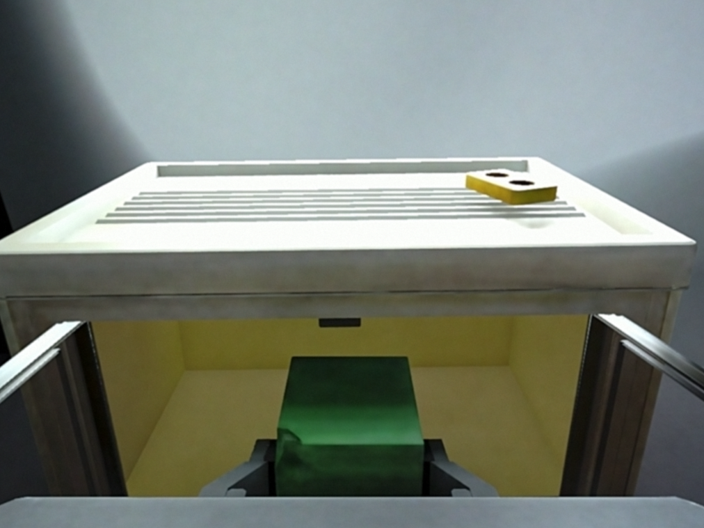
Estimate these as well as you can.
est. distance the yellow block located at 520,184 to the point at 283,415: 0.16 metres
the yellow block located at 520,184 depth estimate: 0.27 metres
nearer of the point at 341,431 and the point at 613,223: The point at 341,431
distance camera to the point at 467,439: 0.34 metres
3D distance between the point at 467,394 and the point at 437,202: 0.17 metres
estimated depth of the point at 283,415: 0.18 metres
